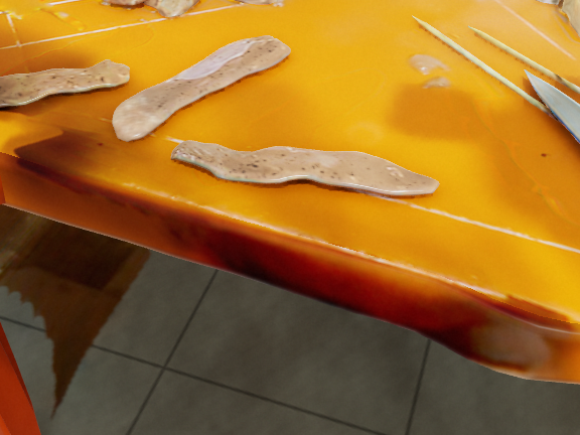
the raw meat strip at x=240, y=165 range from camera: 0.385 meters.
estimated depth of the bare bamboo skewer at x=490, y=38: 0.488 meters.
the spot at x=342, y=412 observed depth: 1.117 meters.
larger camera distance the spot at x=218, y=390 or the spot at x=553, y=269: The spot at x=218, y=390.
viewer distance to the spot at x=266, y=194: 0.378 meters.
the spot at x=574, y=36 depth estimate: 0.500 meters.
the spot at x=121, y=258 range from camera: 1.328 meters.
